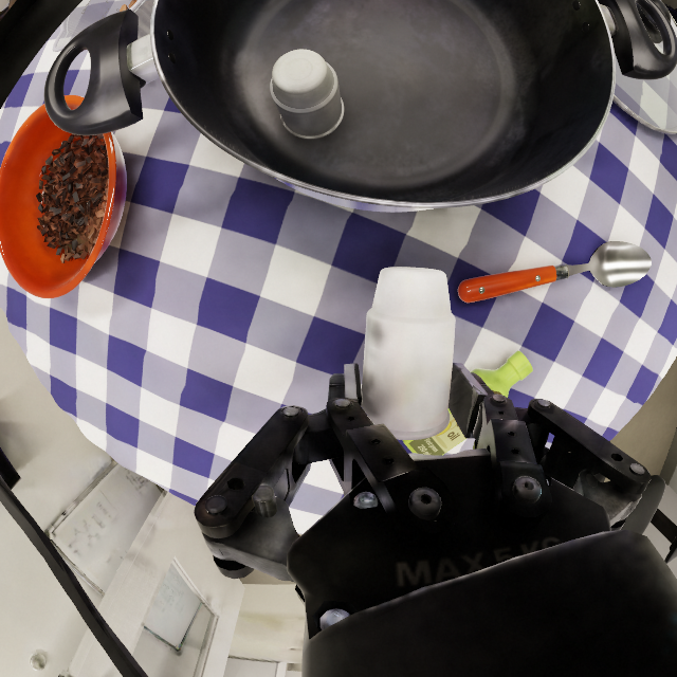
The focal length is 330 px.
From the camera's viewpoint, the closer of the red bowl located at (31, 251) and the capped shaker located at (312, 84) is the capped shaker.
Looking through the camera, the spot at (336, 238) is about 234 mm away.
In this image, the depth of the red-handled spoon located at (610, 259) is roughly 223 mm.
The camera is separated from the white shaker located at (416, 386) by 132 mm.
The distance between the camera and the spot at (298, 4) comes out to 166 mm.
